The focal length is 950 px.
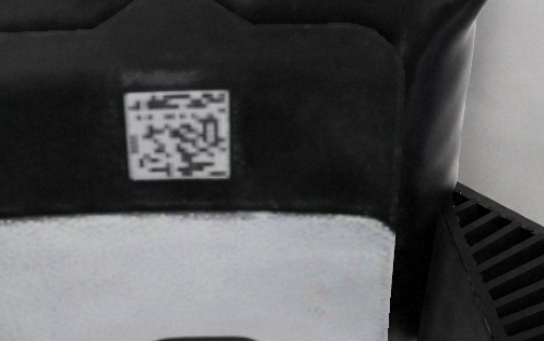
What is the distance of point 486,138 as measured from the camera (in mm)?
161

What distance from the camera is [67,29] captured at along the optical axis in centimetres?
10.9

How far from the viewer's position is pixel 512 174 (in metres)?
0.17

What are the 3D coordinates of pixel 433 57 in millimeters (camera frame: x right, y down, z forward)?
(19, -13, 114)

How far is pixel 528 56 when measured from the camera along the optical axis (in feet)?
0.50

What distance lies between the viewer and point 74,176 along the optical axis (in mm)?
116

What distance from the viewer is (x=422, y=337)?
144mm

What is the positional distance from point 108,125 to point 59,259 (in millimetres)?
20

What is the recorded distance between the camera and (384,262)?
0.12 m

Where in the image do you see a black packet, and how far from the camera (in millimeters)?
(148, 215), 119 millimeters

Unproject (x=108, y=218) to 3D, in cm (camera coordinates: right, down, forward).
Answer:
(-2.0, 0.6, 11.9)

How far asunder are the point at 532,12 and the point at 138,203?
0.07m

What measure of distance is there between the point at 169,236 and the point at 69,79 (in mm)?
25

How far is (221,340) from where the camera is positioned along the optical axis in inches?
5.17

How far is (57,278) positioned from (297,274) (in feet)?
0.10
